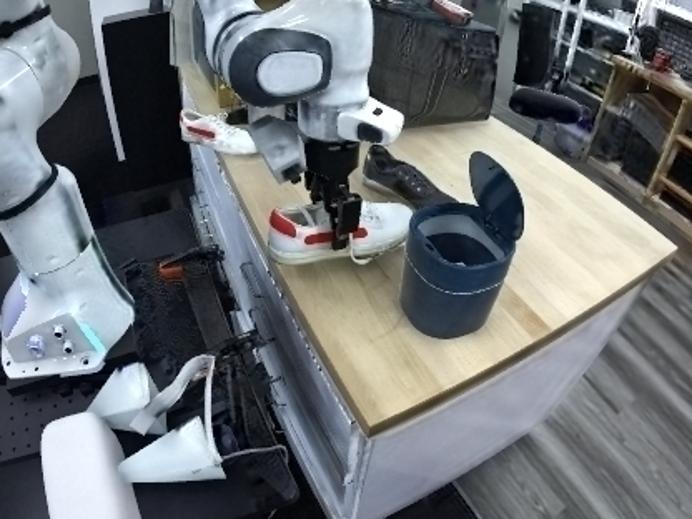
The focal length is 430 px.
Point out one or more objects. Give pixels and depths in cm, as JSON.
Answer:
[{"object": "drawer", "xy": [300, 353], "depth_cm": 68.1}, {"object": "headset", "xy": [87, 478], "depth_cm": 33.9}, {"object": "blue container", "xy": [431, 313], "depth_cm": 55.1}]

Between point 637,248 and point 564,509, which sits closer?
point 637,248

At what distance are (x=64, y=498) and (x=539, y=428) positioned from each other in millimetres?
1464

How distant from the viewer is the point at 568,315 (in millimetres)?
619

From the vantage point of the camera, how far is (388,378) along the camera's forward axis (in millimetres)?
532

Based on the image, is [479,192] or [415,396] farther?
[479,192]

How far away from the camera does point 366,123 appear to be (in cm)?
47.7

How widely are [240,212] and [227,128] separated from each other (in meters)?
0.219

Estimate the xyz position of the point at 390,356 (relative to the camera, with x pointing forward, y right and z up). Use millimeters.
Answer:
(557, 58, -129)

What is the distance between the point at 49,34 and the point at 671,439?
2.063 m

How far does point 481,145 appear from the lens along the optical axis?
1052 mm

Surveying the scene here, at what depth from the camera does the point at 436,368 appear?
0.545 meters

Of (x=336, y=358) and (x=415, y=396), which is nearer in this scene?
(x=415, y=396)

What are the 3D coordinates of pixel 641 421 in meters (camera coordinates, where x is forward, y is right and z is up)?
(1.332, 1.153, -0.654)

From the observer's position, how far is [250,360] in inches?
22.84

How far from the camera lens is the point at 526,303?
637mm

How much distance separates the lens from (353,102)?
47.1 cm

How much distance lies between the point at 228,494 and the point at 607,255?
0.769 metres
